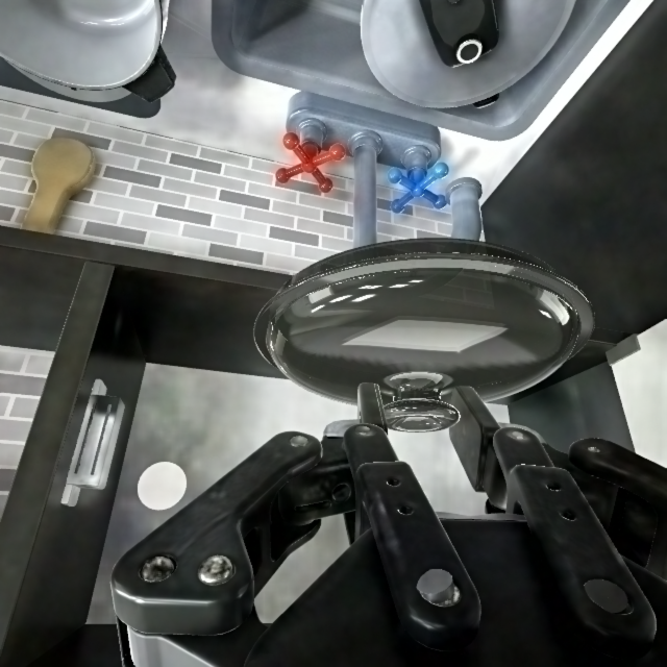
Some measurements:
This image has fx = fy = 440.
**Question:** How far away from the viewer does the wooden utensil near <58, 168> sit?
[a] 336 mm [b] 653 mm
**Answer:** a

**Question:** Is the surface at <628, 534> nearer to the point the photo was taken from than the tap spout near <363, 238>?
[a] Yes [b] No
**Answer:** a

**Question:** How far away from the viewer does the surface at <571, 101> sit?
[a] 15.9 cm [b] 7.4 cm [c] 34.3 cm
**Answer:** c

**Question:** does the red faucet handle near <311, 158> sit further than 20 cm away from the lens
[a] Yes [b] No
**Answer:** a

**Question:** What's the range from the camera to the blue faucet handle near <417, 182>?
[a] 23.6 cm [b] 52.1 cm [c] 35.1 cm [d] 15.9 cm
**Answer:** c

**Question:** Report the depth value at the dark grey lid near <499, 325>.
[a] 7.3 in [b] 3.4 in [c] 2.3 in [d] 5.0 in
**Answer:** d

